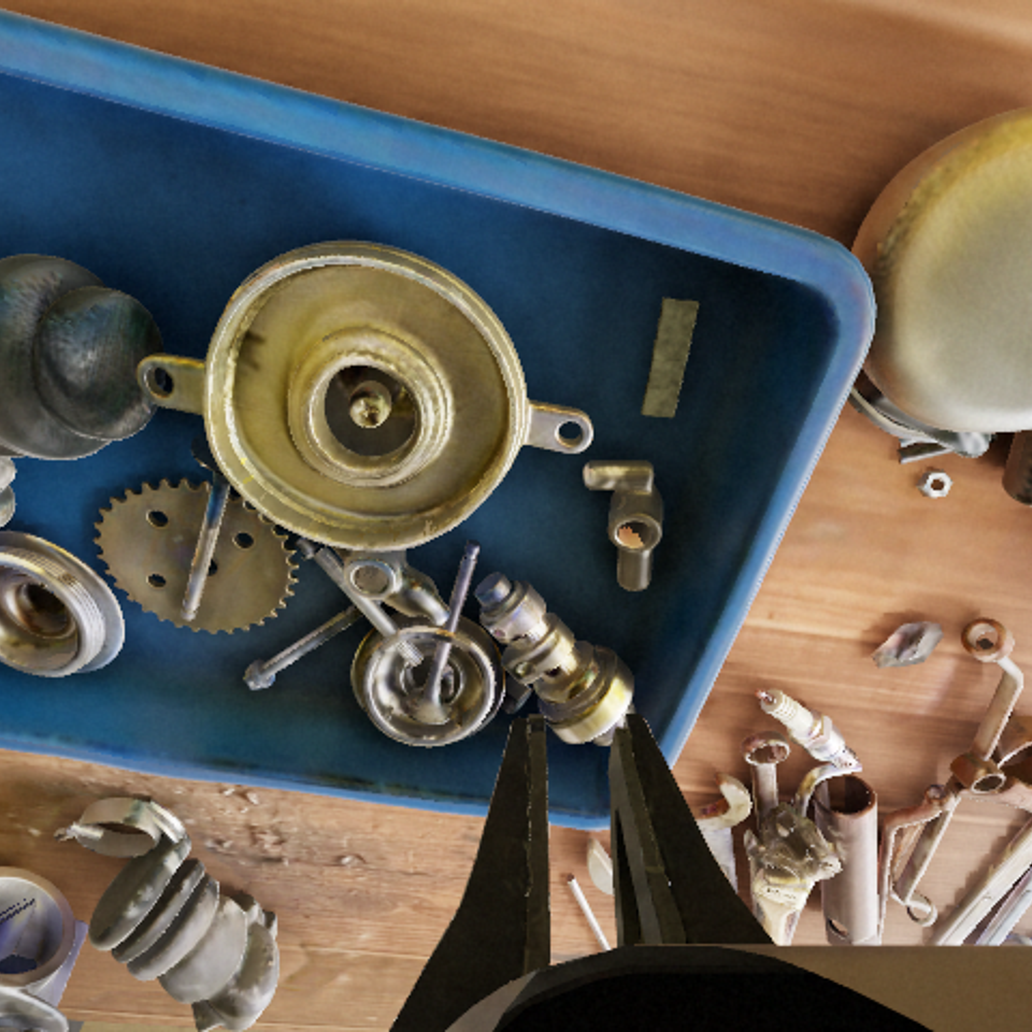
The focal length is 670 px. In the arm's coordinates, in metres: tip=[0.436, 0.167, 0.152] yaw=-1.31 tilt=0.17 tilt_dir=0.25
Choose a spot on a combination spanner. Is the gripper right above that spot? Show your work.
Combination spanner: pixel (1024, 839)
Going straight down, the gripper lands at: (558, 489)
Error right in the image ≈ 0.197 m
Error up in the image ≈ -0.169 m
Image right, in the arm's axes = (cos(yaw), sin(yaw)) = (cos(-1.31), sin(-1.31)) = (0.258, -0.966)
Image up, in the arm's axes = (-sin(yaw), cos(yaw)) = (0.966, 0.258)
Move = error right · image right + error up · image up = 0.197 · (0.258, -0.966) + (-0.169) · (0.966, 0.258) = (-0.112, -0.234) m
Goal = tip + move = (0.436, 0.167) + (-0.112, -0.234) = (0.324, -0.067) m
Distance to move = √((-0.112)² + (-0.234)²) = 0.259 m
Lined up (within 0.02 m)? 0.259 ≥ 0.02, so no
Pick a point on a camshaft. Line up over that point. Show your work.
Camshaft: pixel (577, 680)
Going straight down, the gripper lands at: (558, 489)
Error right in the image ≈ 0.006 m
Error up in the image ≈ -0.052 m
Image right, in the arm's axes = (cos(yaw), sin(yaw)) = (cos(-1.31), sin(-1.31)) = (0.258, -0.966)
Image up, in the arm's axes = (-sin(yaw), cos(yaw)) = (0.966, 0.258)
Move = error right · image right + error up · image up = 0.006 · (0.258, -0.966) + (-0.052) · (0.966, 0.258) = (-0.049, -0.019) m
Goal = tip + move = (0.436, 0.167) + (-0.049, -0.019) = (0.387, 0.148) m
Distance to move = √((-0.049)² + (-0.019)²) = 0.053 m
Lined up to begin with (within 0.02 m)? 0.053 ≥ 0.02, so no
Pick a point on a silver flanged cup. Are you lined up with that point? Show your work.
Silver flanged cup: pixel (52, 635)
Going straight down, the gripper lands at: (558, 489)
Error right in the image ≈ -0.157 m
Error up in the image ≈ -0.046 m
Image right, in the arm's axes = (cos(yaw), sin(yaw)) = (cos(-1.31), sin(-1.31)) = (0.258, -0.966)
Image up, in the arm's axes = (-sin(yaw), cos(yaw)) = (0.966, 0.258)
Move = error right · image right + error up · image up = -0.157 · (0.258, -0.966) + (-0.046) · (0.966, 0.258) = (-0.085, 0.140) m
Goal = tip + move = (0.436, 0.167) + (-0.085, 0.140) = (0.351, 0.307) m
Distance to move = √((-0.085)² + 0.140²) = 0.164 m
Lined up (within 0.02 m)? 0.164 ≥ 0.02, so no
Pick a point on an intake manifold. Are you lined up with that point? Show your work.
Intake manifold: pixel (59, 353)
Going straight down, the gripper lands at: (558, 489)
Error right in the image ≈ -0.104 m
Error up in the image ≈ 0.050 m
Image right, in the arm's axes = (cos(yaw), sin(yaw)) = (cos(-1.31), sin(-1.31)) = (0.258, -0.966)
Image up, in the arm's axes = (-sin(yaw), cos(yaw)) = (0.966, 0.258)
Move = error right · image right + error up · image up = -0.104 · (0.258, -0.966) + 0.050 · (0.966, 0.258) = (0.021, 0.113) m
Goal = tip + move = (0.436, 0.167) + (0.021, 0.113) = (0.457, 0.280) m
Distance to move = √(0.021² + 0.113²) = 0.115 m
Lined up (within 0.02 m)? 0.115 ≥ 0.02, so no
